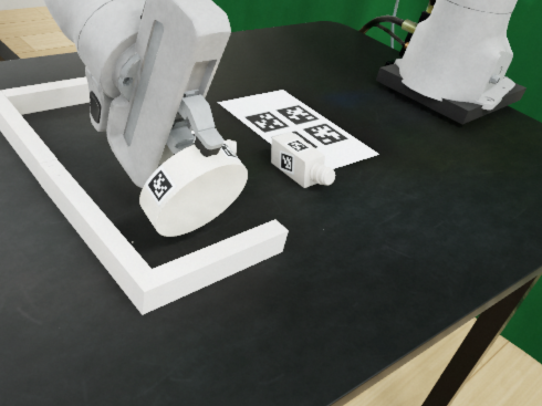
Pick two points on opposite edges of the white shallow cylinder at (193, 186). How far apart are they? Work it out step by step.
Physical size ≈ 9.5 cm
Opposite edges: (148, 218), (236, 156)
Apparent size = sqrt((236 - 148)^2 + (218 - 156)^2) = 108 px
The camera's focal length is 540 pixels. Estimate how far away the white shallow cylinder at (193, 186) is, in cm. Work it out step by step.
Depth = focal length * physical size / apparent size = 540 * 9.5 / 108 = 47.5 cm
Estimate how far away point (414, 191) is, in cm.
68.5
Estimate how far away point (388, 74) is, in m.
0.921
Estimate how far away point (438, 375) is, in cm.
138.3
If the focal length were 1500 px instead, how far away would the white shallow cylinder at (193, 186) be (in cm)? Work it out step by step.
Depth = focal length * physical size / apparent size = 1500 * 9.5 / 108 = 131.9 cm
